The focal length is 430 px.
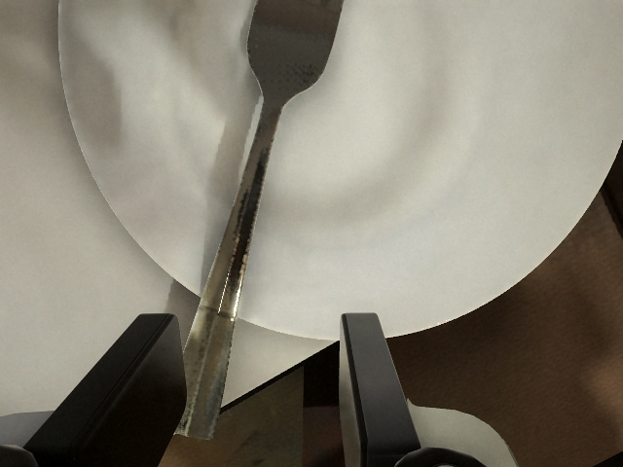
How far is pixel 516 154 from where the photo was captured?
5.69 inches

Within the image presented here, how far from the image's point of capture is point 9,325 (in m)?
0.17

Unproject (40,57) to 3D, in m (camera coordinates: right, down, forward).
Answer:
(-0.089, -0.058, 0.142)

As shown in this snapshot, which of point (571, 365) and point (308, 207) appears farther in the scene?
point (571, 365)

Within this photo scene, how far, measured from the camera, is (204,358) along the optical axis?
0.488 ft

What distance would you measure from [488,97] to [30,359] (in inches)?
7.75

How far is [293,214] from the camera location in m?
0.15

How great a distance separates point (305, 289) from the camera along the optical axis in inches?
6.02

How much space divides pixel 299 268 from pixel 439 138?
0.217ft

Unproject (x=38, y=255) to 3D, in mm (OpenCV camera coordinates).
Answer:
(-101, 8, 161)

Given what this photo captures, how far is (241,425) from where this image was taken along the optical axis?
106.3cm

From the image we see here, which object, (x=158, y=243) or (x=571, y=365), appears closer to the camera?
(x=158, y=243)

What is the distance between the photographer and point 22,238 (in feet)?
0.52

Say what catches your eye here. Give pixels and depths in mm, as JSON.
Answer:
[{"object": "silver fork", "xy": [301, 35], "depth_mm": 136}]

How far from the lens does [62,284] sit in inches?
6.45

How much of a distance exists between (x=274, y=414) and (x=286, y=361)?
96.8 cm

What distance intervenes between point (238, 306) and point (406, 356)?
944 mm

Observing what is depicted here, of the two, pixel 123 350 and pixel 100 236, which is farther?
pixel 100 236
